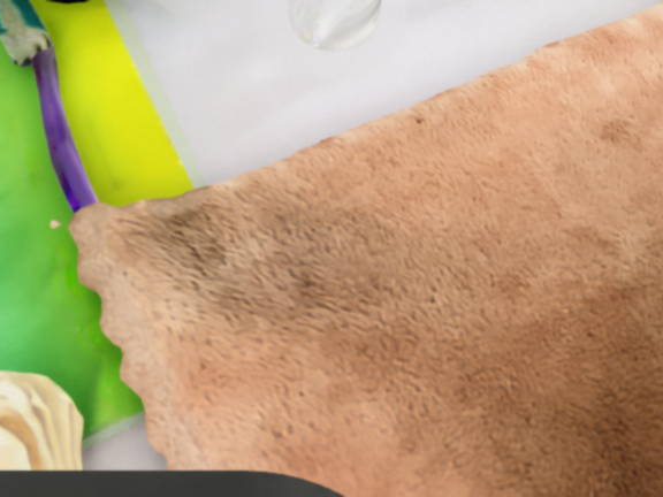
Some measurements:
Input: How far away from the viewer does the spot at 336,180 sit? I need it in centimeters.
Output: 26.1 centimeters
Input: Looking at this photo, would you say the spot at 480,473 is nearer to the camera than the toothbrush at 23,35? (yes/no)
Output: Yes
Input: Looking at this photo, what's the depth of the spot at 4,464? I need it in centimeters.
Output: 20.3 centimeters
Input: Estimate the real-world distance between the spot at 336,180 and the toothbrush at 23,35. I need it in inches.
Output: 4.2 inches
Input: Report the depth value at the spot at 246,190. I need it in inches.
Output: 10.2 inches
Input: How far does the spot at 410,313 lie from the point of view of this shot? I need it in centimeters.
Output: 24.3 centimeters
